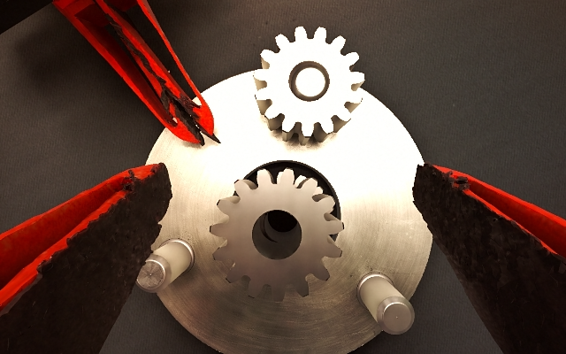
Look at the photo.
### What distance is the gear seen at <312, 237> from the camera at?
0.093 meters.

### Check whether the distance from the camera to the spot at <195, 115> is below 0.05 meters.
No.

### i need the depth for the spot at <98, 333>
0.050 meters.

### Now find how far the gear seen at <312, 237> is from the spot at <409, 273>.
0.070 meters.

### How far back from the lens is the spot at <309, 103>?
0.111 meters.

### Do you think the spot at <409, 126> or the spot at <309, 236> is closer to the camera?
The spot at <309, 236>.

